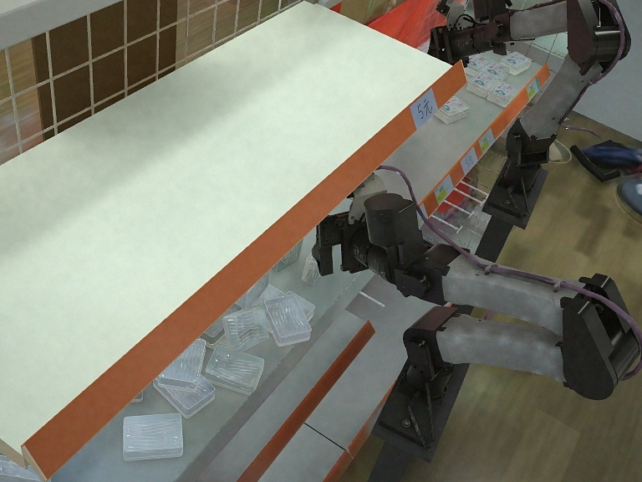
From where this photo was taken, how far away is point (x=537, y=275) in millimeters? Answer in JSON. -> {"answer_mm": 913}
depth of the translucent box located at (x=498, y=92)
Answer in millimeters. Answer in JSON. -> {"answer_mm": 1868}
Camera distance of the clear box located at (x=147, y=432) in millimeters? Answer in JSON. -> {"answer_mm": 1012}
